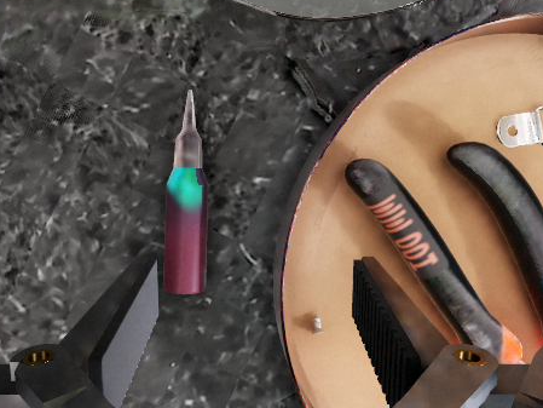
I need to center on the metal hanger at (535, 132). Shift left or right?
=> Right
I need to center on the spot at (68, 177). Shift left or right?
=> Left
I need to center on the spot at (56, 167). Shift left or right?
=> Left
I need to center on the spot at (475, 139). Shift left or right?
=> Right
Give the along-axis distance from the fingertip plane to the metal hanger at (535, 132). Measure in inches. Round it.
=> About 2 in
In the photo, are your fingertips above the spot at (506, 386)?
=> Yes
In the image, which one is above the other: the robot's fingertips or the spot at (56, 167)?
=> The spot at (56, 167)
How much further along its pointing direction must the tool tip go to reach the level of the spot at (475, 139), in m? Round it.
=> About 0.05 m
